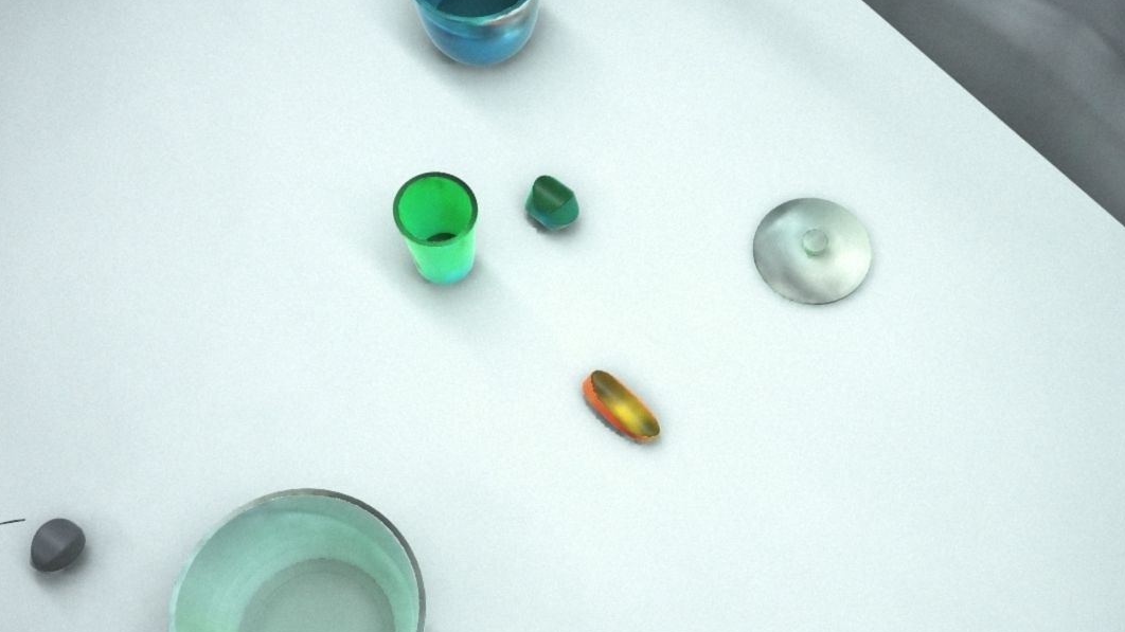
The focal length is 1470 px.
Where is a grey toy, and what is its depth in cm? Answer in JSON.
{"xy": [66, 545], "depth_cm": 99.1}
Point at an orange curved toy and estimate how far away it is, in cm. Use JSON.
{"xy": [634, 414], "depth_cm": 105.3}
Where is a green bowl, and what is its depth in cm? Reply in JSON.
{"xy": [297, 576], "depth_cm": 101.6}
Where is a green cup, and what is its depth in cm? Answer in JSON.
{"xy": [446, 219], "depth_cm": 110.5}
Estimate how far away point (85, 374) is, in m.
1.07
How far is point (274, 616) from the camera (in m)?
1.00
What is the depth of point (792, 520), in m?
1.04
